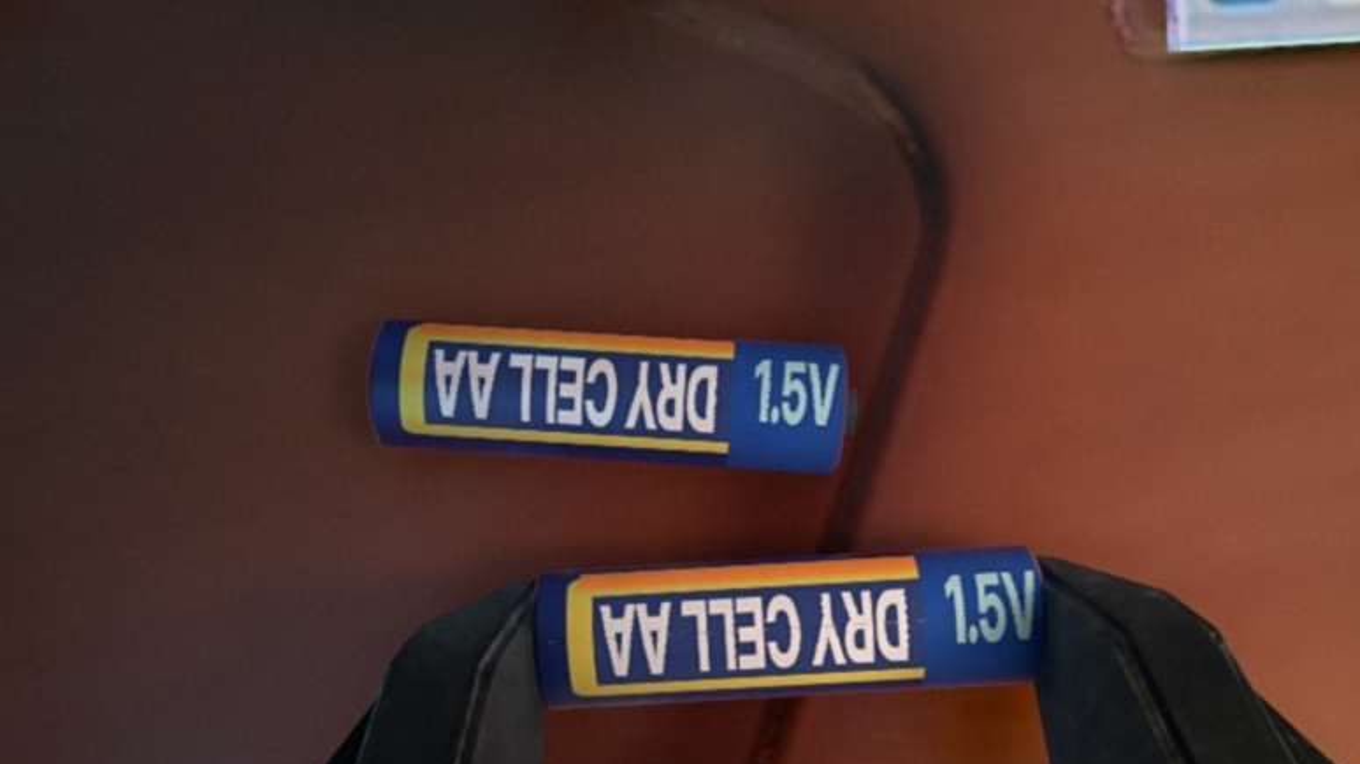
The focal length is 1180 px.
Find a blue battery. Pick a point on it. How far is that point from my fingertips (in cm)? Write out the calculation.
Where the fingertips would meet: pixel (780, 585), depth ≈ 12.4 cm
Blue battery: pixel (665, 383), depth ≈ 12.0 cm
Ahead = object depth - fingertip depth = 12.0 - 12.4 = -0.4 cm
Right of the fingertips ≈ -1.2 cm
Down from the fingertips ≈ -2.1 cm
Straight-line distance = sqrt(ahead^2 + right^2 + down^2) = sqrt((-0.4)^2 + (-1.2)^2 + (-2.1)^2) = 2.5 cm
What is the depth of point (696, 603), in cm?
11.2
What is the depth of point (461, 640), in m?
0.099
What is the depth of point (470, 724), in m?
0.088
